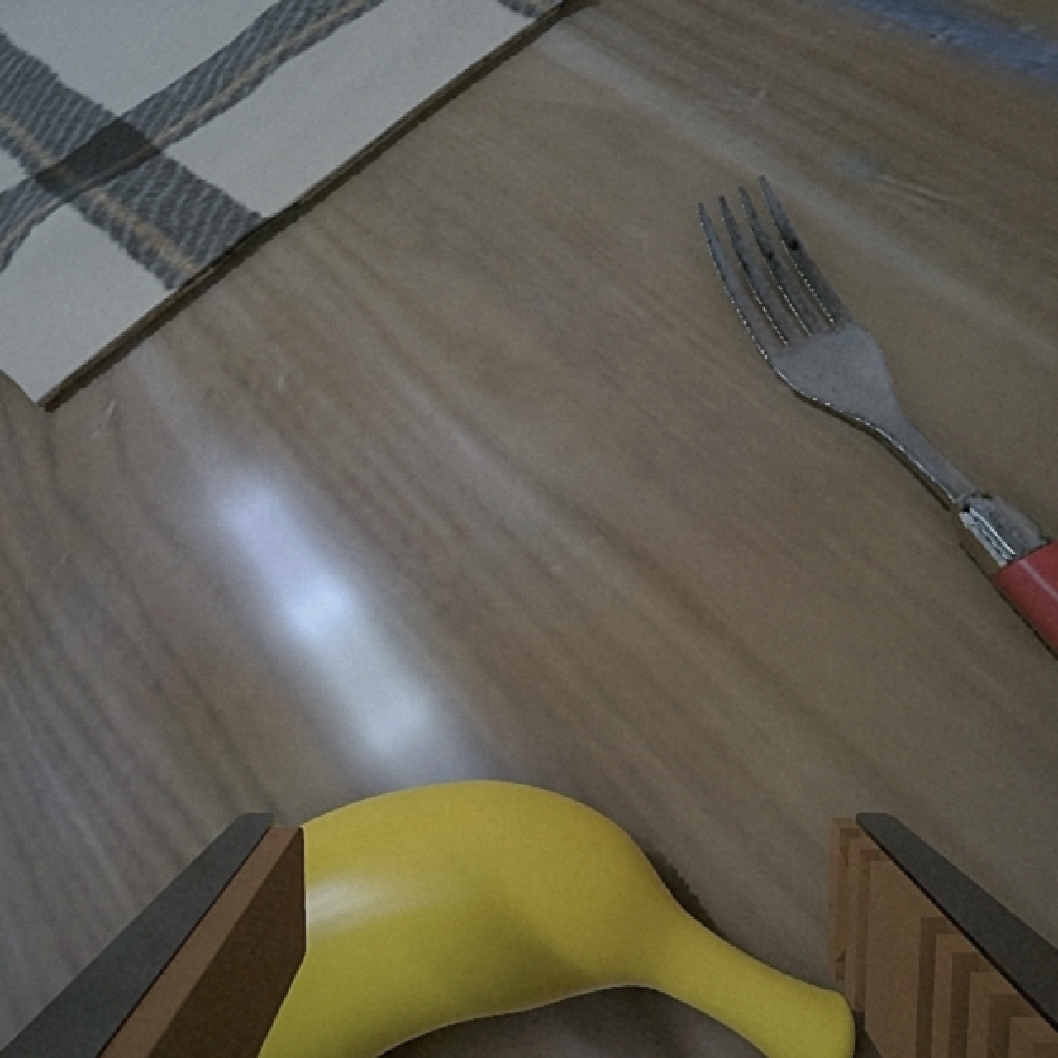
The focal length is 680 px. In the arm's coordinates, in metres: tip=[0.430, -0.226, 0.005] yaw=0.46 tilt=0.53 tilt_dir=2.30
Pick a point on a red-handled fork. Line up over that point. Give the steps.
Red-handled fork: pixel (852, 376)
Where the gripper would land: (589, 875)
Offset right in the picture ≈ 0.064 m
Offset up in the picture ≈ 0.105 m
Picture right, in the arm's axes = (cos(yaw), sin(yaw)) = (cos(0.46), sin(0.46)) = (0.896, 0.444)
Picture up, in the arm's axes = (-sin(yaw), cos(yaw)) = (-0.444, 0.896)
Move = offset right × picture right + offset up × picture up = 0.064 × (0.896, 0.444) + 0.105 × (-0.444, 0.896) = (0.011, 0.122) m
Goal = tip + move = (0.430, -0.226) + (0.011, 0.122) = (0.441, -0.104) m
Length of the move = √(0.011² + 0.122²) = 0.122 m
Lined up before moving (within 0.02 m)? 0.122 ≥ 0.02, so no
